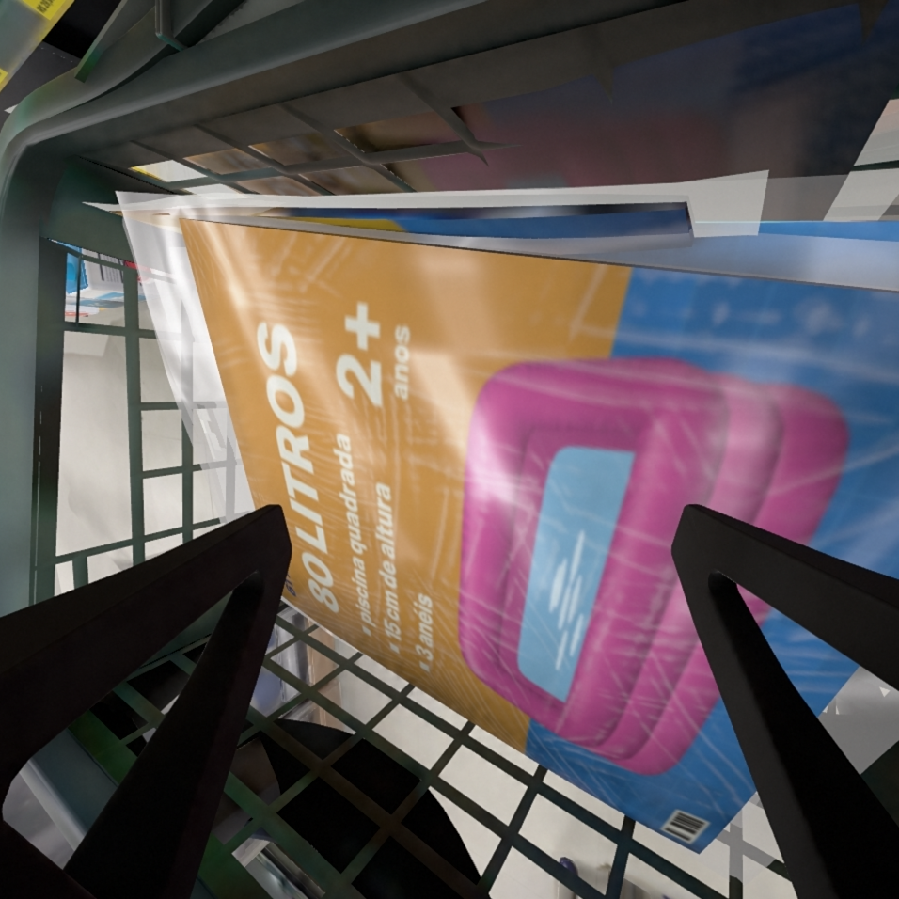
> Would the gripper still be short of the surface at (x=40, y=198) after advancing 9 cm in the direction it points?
Yes
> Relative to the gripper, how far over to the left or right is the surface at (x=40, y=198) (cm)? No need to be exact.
Left: 21 cm
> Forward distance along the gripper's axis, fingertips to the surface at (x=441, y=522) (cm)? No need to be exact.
Approximately 6 cm
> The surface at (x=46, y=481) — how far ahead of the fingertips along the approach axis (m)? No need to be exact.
Approximately 0.13 m
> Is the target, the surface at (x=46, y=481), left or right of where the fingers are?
Left
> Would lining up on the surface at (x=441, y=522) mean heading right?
No
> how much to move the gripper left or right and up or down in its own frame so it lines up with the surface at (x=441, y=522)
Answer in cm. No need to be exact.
Left: 1 cm / down: 5 cm
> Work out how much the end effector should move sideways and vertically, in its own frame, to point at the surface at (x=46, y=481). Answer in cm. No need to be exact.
Left: 24 cm / down: 8 cm
